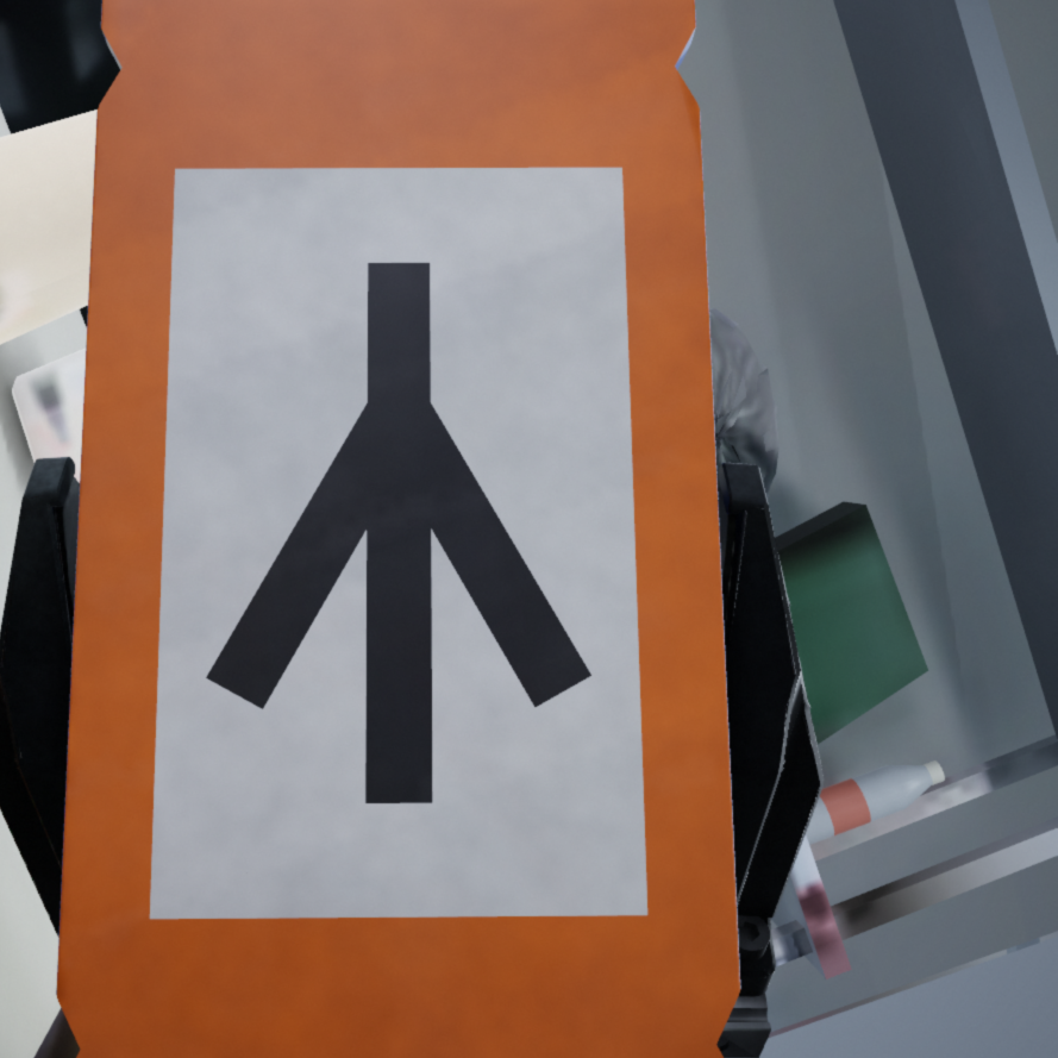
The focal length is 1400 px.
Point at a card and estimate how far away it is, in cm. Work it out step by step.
Pixel: (360, 980)
Edge pixels: (74, 603), (723, 603)
Apparent size = 723 - 74 = 649 px
Real size ≈ 6.0 cm
Depth = focal length * real size / apparent size = 1400 * 6.0 / 649 = 12.9 cm
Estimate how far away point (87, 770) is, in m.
0.126
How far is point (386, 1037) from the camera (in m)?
0.121
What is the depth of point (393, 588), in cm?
12.9
